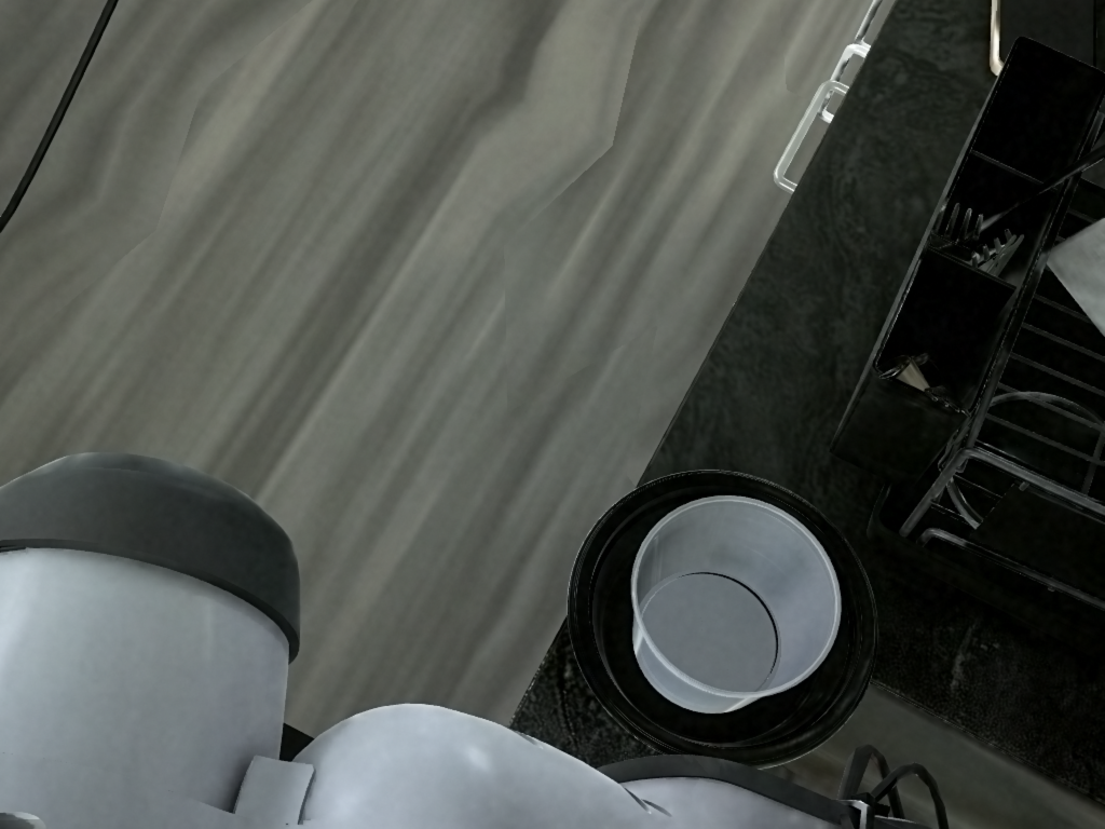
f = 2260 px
> Tell me the width of the round plastic tub in the real world. Answer in feet.
0.4 feet, roughly.
> How far away does the round plastic tub sit from the point where this was shot? Answer in feet.
That's 4.3 feet.
